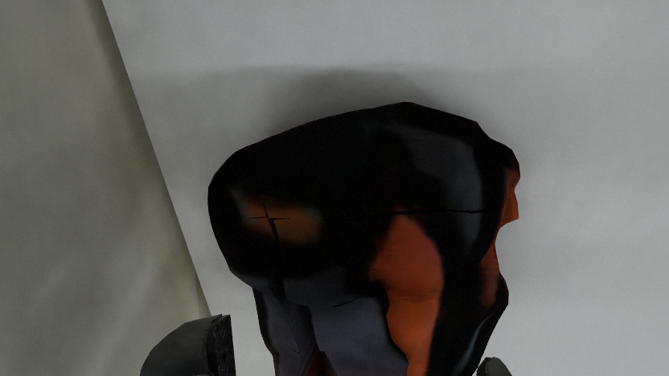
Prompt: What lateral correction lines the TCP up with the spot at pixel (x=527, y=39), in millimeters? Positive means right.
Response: 71

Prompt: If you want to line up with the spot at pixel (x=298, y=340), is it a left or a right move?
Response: left

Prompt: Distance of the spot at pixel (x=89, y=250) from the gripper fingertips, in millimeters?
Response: 130

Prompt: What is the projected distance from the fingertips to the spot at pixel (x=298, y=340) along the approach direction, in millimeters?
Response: 27

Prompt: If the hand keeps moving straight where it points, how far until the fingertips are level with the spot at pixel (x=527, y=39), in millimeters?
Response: 61

